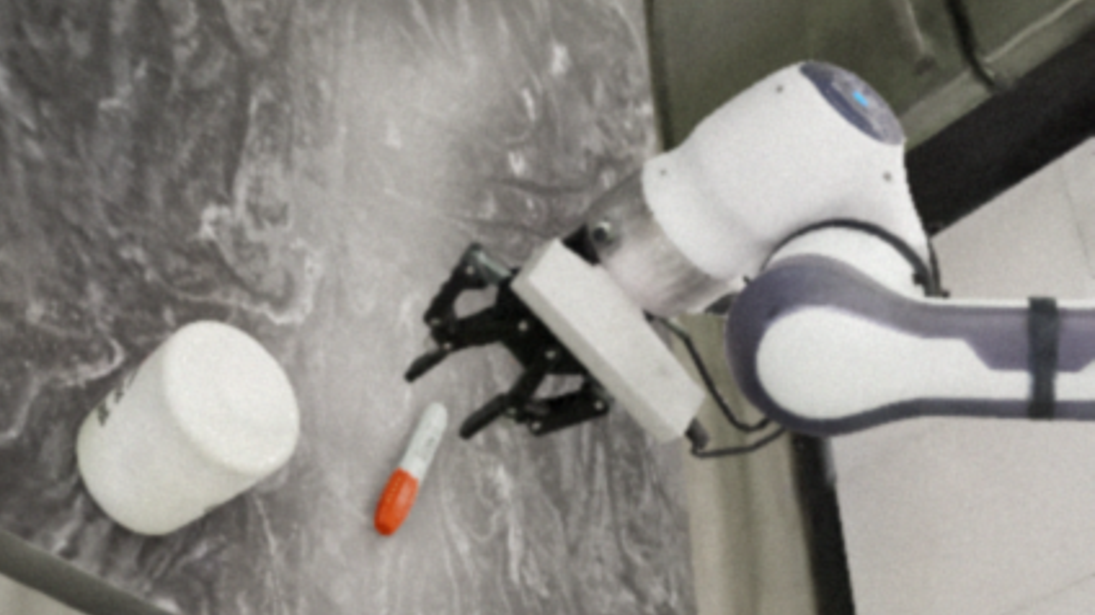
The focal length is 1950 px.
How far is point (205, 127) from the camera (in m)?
1.427
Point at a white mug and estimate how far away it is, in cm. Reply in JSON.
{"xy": [225, 401], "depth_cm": 113.0}
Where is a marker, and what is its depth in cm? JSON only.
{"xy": [422, 440], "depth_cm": 137.0}
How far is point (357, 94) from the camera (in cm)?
157.6
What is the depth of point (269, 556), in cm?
123.6
